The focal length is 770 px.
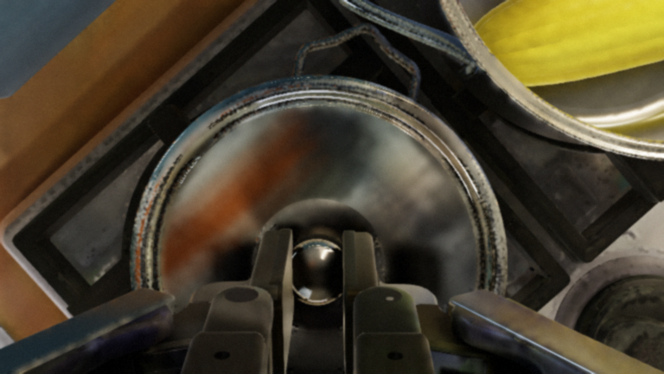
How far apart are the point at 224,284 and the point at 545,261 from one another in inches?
5.34

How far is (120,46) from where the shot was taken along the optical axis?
0.927 feet

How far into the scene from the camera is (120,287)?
251mm

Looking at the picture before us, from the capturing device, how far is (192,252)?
203 millimetres

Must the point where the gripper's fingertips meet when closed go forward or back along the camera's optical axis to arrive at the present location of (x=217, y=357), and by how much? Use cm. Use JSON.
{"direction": "back", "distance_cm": 7.5}

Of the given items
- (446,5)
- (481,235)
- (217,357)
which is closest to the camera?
(217,357)

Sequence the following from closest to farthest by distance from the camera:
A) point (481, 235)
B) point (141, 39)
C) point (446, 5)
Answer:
point (446, 5), point (481, 235), point (141, 39)

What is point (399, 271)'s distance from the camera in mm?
202

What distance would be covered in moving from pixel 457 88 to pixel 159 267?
4.92 inches

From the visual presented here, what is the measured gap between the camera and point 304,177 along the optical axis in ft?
0.659

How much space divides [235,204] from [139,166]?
0.082 meters

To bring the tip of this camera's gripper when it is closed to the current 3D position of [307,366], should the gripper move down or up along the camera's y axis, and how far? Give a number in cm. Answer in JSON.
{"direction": "down", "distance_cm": 2.6}

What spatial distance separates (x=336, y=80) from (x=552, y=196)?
0.353 ft

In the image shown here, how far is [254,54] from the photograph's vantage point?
0.266 metres

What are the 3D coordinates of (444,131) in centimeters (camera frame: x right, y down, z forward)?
(2.9, -1.5, 20.0)

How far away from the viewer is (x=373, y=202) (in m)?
0.201

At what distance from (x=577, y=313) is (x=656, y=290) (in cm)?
2.7

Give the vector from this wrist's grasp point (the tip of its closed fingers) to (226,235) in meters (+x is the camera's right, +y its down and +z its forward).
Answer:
(-0.024, -0.009, 0.009)

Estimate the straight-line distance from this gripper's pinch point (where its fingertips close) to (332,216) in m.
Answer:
0.017

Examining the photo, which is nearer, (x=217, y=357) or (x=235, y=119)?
(x=217, y=357)

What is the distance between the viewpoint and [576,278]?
0.895 feet

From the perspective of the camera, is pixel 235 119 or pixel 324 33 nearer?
pixel 235 119

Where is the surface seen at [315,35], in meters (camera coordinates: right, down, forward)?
(-0.006, -0.053, 0.269)

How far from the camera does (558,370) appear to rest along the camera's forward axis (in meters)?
0.124

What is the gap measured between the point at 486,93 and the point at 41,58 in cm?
13.1

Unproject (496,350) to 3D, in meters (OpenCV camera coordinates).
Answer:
(0.029, 0.028, 0.133)

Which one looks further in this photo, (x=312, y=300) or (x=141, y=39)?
(x=141, y=39)
